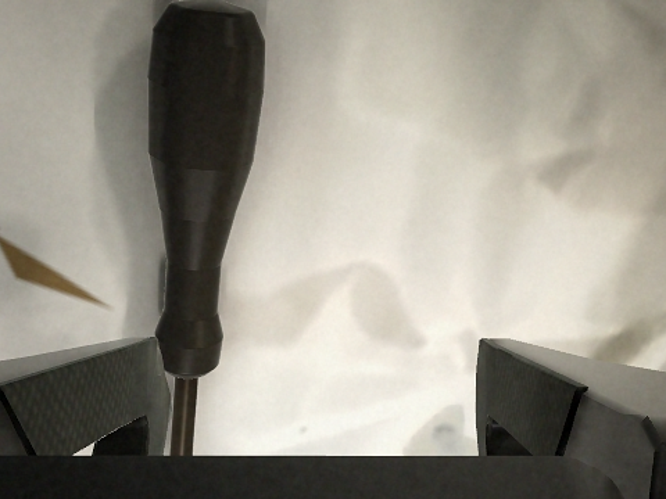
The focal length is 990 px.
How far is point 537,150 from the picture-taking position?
0.241 metres

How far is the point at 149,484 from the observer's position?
6.3 cm

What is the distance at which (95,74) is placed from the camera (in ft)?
0.738

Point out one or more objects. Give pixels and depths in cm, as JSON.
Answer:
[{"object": "black handled screwdriver", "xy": [214, 36], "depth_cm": 20.2}]

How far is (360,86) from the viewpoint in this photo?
232 mm

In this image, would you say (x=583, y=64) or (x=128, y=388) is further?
(x=583, y=64)

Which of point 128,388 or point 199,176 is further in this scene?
point 199,176

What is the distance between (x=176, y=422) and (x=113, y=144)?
0.069 meters

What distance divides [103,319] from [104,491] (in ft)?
0.607

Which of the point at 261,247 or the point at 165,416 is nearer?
the point at 165,416

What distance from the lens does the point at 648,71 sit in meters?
0.238

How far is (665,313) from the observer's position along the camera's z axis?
25.9 centimetres

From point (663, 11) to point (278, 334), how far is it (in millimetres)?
122

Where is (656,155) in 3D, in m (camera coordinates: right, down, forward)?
(0.081, -0.023, 0.245)

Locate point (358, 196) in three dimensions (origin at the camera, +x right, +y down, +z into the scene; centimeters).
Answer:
(0.6, -1.3, 24.0)

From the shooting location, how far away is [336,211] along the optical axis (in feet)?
0.790

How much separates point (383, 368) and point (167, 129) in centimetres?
8.6

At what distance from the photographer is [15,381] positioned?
0.090m
